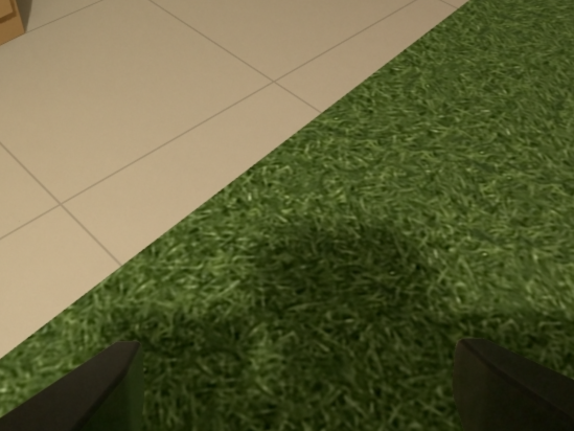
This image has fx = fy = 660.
(1) How far away does the point at (534, 386) sit from the point where this was shot (feet)? Format: JSON
Solution: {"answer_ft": 0.3}
(2) What's the depth of the point at (251, 132) in this frame (feet)? Format: JSON
Solution: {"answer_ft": 4.7}
(3) is the point at (114, 112) closer than 10 ft to the camera
Format: JSON
Solution: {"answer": true}
(4) Relative to the point at (98, 422), how far back does the point at (254, 136) sit (feet)? Format: JSON
Solution: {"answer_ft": 4.4}
(5) So how far is the point at (114, 112) from the point at (25, 281) (feet)? Format: JSON
Solution: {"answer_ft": 1.5}
(6) In three-dimensional space, how far apart are the point at (534, 386) and the point at (98, 422) (feet)? Format: JSON
Solution: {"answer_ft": 0.2}
(7) What's the distance from my viewpoint to the point at (25, 281) (feet)? Format: JSON
Solution: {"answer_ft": 3.7}
